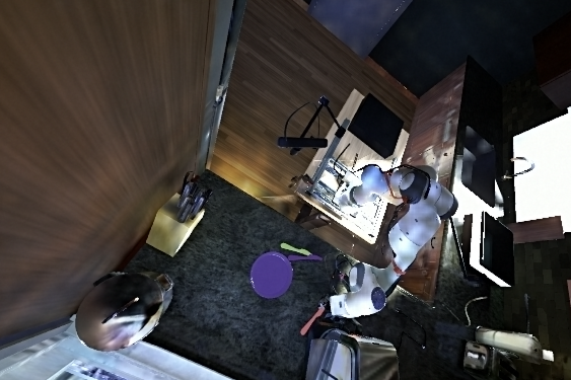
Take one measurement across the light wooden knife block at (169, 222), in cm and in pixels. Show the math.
Real size ≈ 13.5 cm
Edge pixels: (156, 214), (189, 234)
Size in the image = √((189 − 156)² + (234 − 214)²) = 39 px
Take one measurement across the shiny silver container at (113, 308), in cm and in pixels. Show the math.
Real size ≈ 16.2 cm
Edge pixels: (101, 282), (143, 336)
Size in the image = √((143 − 101)² + (336 − 282)²) = 68 px
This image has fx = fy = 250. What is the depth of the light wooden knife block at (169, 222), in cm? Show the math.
Distance = focal length × real size ÷ size in the image = 250 × 13.5 ÷ 39 = 86.5 cm
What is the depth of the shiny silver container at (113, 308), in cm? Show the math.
Distance = focal length × real size ÷ size in the image = 250 × 16.2 ÷ 68 = 59.6 cm
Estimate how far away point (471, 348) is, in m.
1.37
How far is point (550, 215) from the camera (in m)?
1.79
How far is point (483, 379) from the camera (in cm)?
128.3
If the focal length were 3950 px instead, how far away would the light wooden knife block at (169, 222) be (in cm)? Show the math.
Distance = focal length × real size ÷ size in the image = 3950 × 13.5 ÷ 39 = 1367.3 cm
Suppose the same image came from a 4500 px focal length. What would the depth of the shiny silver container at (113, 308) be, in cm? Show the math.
Distance = focal length × real size ÷ size in the image = 4500 × 16.2 ÷ 68 = 1072.1 cm
